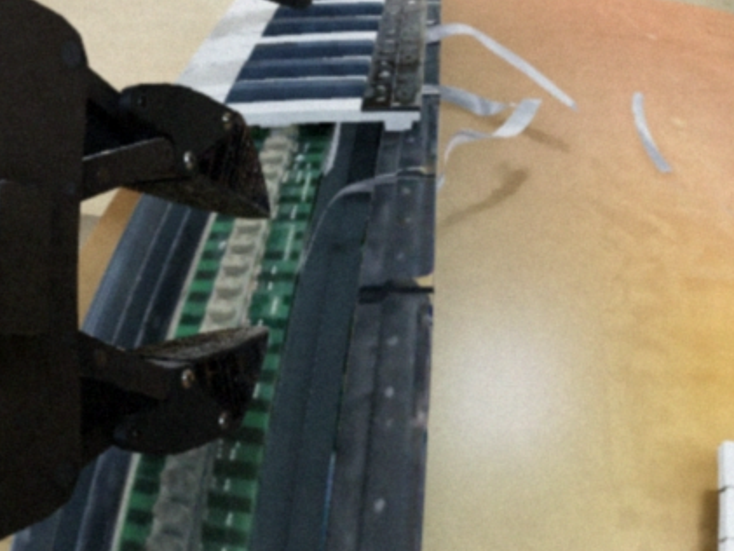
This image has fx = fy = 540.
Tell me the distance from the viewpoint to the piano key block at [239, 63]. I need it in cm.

36.1 centimetres.

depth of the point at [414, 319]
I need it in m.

0.227 metres.

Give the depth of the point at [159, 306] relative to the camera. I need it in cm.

29.4 centimetres.

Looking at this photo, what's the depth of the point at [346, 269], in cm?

30.6 centimetres.

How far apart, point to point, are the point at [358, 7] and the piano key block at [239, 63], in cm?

10.8 centimetres.

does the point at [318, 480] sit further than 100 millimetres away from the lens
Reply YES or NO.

YES.

